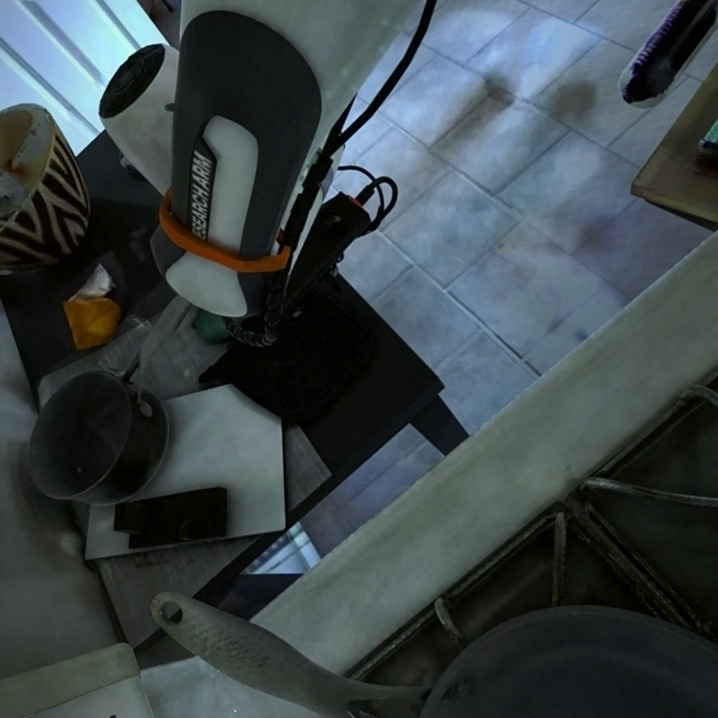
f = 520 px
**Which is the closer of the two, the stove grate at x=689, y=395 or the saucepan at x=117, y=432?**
stove grate

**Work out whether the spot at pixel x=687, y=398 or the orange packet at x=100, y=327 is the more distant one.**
orange packet at x=100, y=327

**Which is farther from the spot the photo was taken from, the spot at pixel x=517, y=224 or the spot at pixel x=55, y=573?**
spot at pixel x=517, y=224

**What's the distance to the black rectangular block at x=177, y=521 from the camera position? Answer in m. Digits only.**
0.637

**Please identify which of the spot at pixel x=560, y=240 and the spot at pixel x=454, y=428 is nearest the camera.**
spot at pixel x=454, y=428

